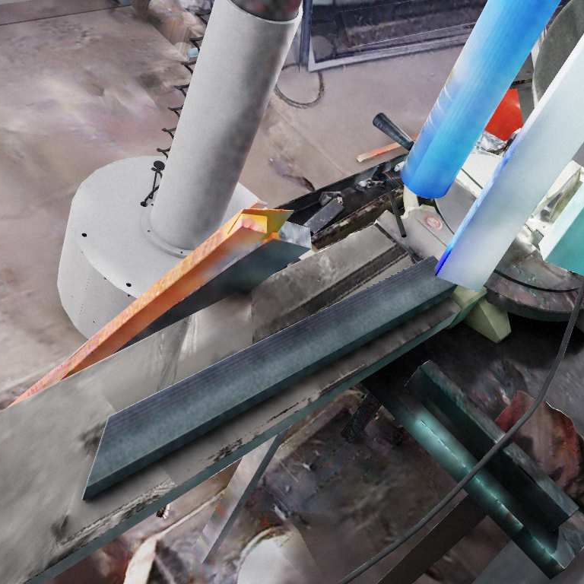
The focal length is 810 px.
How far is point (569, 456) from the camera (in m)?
0.984
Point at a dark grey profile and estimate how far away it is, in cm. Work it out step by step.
Position in the image: (217, 390)
Edges: (244, 348), (271, 395)
Size in pixels = sqrt((271 - 244)**2 + (395 - 348)**2) = 54 px
Real size ~ 5.6 cm
Depth = focal length * real size / size in pixels = 810 * 5.6 / 54 = 84.0 cm
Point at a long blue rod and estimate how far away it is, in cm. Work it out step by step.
Position in the image: (496, 61)
Edges: (449, 74), (499, 104)
Size in pixels = sqrt((499 - 449)**2 + (104 - 74)**2) = 58 px
Real size ~ 4.4 cm
Depth = focal length * real size / size in pixels = 810 * 4.4 / 58 = 61.4 cm
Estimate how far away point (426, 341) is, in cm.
108.9
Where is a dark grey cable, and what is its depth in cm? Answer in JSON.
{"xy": [506, 436], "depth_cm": 94.4}
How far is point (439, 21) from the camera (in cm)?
333.0
